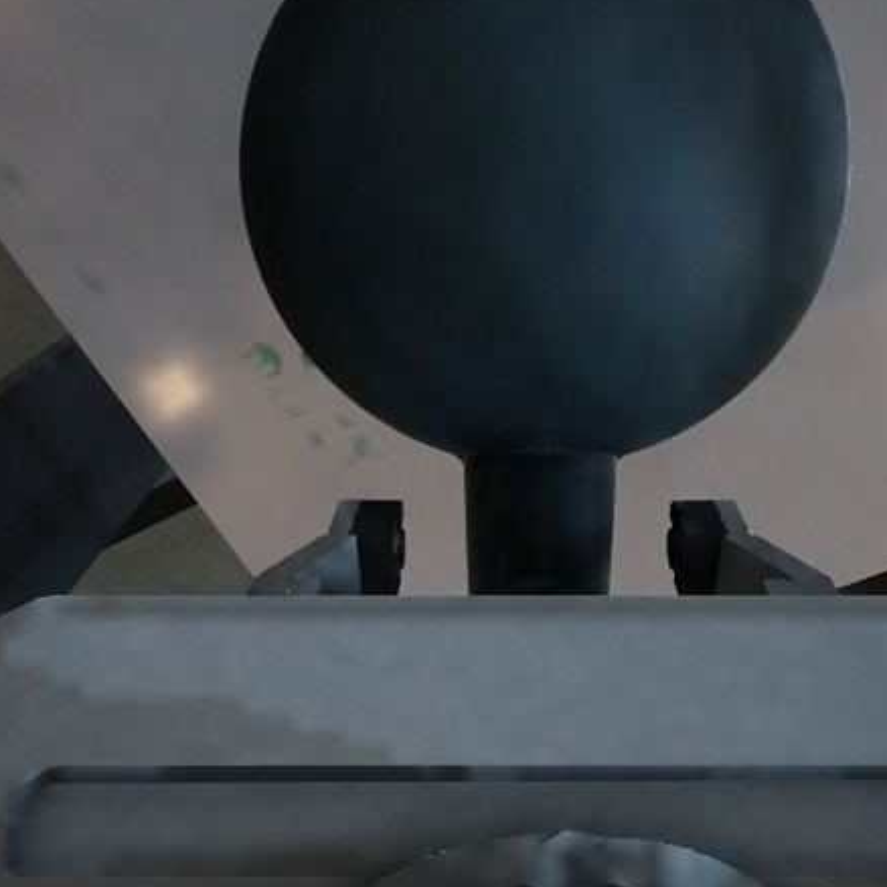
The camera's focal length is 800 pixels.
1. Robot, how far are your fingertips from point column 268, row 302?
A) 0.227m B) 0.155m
A
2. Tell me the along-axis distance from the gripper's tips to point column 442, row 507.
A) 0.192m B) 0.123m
A
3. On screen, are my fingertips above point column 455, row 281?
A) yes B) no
B
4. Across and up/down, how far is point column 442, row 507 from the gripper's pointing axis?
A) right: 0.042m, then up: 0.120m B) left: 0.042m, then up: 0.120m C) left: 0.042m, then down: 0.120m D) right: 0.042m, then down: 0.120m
C
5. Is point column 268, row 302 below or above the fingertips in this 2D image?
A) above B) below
A
